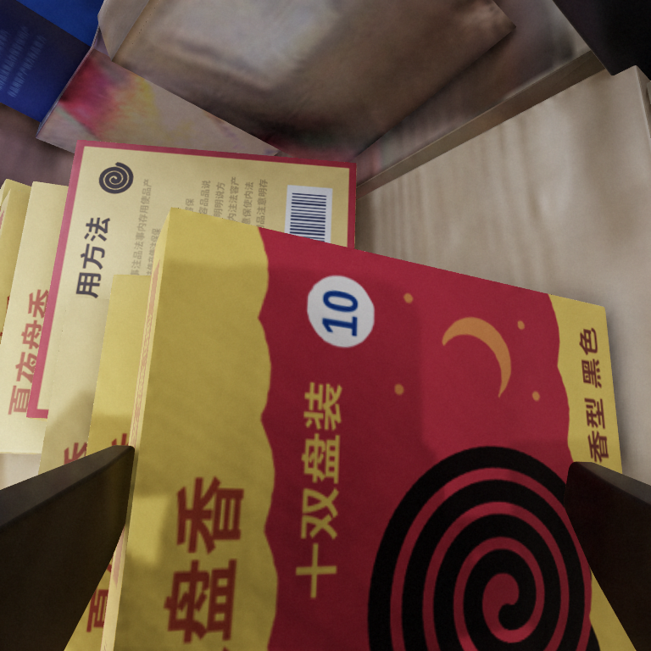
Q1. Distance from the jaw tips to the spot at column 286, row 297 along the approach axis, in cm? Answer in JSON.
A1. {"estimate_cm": 2.1}

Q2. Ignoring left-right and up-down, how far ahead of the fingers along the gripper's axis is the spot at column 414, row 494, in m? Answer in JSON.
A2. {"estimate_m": 0.012}

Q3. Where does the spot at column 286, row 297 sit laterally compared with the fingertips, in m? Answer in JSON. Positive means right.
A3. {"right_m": -0.014}

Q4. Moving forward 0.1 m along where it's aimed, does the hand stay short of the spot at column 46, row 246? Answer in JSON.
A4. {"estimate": true}

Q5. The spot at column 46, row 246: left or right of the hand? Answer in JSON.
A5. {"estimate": "left"}

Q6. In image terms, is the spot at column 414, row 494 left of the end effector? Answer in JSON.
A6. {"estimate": false}

